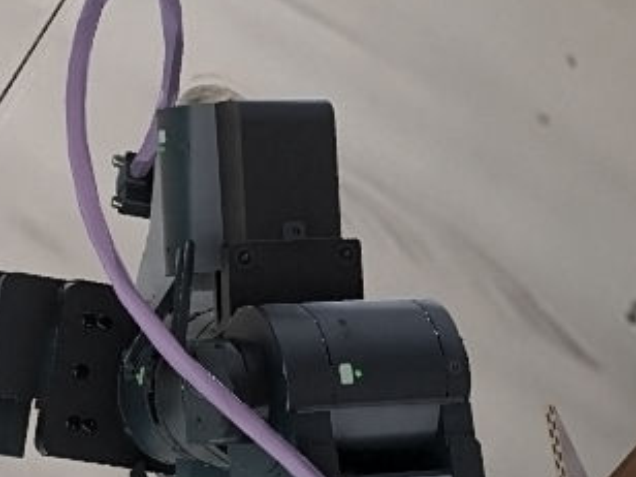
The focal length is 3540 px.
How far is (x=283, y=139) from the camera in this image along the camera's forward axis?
47.13 inches

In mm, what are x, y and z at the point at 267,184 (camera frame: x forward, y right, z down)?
(1194, -17, -18)

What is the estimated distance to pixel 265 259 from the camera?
1192 mm

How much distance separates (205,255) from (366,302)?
0.073 m

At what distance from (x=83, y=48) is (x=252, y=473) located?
0.154 meters

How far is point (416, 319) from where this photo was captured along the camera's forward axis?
3.802 ft

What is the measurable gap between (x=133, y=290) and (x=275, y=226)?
114 mm

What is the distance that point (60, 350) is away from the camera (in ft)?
4.252

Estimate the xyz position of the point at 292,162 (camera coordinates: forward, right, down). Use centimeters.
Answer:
(119.8, -0.9, -2.6)

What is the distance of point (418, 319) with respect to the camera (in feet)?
3.803

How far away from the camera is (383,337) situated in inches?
45.19

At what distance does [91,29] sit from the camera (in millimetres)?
1111

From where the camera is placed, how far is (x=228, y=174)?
1.202 meters

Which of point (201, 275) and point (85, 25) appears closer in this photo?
point (85, 25)

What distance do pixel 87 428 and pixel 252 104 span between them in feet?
0.541

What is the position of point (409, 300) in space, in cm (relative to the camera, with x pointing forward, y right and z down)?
(117.1, 3.0, 2.0)

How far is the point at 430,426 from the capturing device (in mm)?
1151

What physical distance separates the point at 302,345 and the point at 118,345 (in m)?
0.182

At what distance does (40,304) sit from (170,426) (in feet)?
0.327

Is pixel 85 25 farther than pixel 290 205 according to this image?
No
